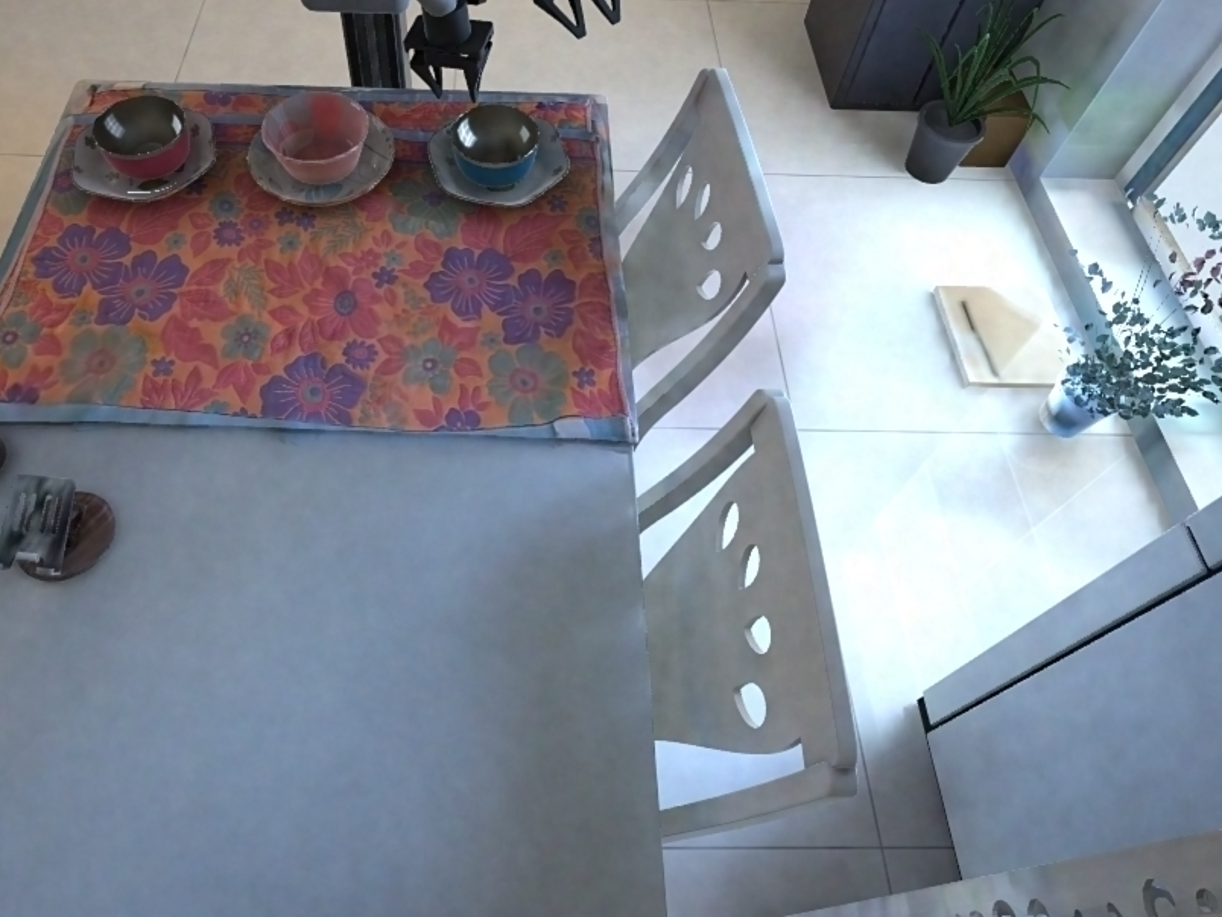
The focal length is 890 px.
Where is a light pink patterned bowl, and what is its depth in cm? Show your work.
Position in the image: (321, 136)
Edges: (264, 118), (361, 152)
Apparent span = √((361 - 264)² + (152 - 118)²) = 103 px
Physical span ≈ 14.1 cm
Distance = focal length · physical span / apparent span = 890 · 14.1 / 103 = 121.8 cm
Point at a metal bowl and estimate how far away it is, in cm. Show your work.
Position in the image: (145, 133)
Edges: (92, 137), (189, 137)
Apparent span = 189 - 92 = 97 px
Physical span ≈ 12.7 cm
Distance = focal length · physical span / apparent span = 890 · 12.7 / 97 = 116.5 cm
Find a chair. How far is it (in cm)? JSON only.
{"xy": [698, 692], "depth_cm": 93.2}
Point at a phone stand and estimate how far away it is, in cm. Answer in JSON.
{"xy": [49, 539], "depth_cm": 88.0}
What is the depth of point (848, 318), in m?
2.109
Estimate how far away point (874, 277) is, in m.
2.188
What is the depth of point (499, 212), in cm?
123.2
